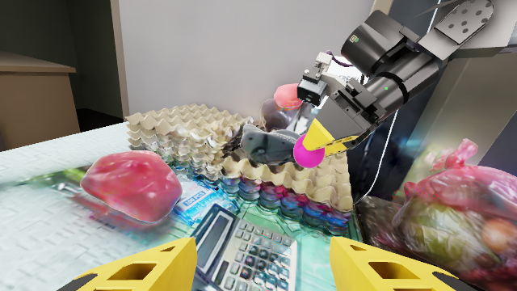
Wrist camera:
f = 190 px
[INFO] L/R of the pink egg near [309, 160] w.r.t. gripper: right
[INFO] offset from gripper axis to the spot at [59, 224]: left by 35.0cm, down by 16.2cm
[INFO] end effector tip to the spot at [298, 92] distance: 26.8cm
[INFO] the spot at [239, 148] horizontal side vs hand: left
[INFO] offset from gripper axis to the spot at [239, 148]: left by 6.0cm, down by 9.3cm
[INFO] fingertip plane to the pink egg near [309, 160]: 16.6cm
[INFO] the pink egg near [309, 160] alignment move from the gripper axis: right by 6.3cm, down by 2.9cm
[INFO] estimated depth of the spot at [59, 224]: 32.4cm
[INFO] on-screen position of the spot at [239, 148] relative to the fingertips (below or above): above
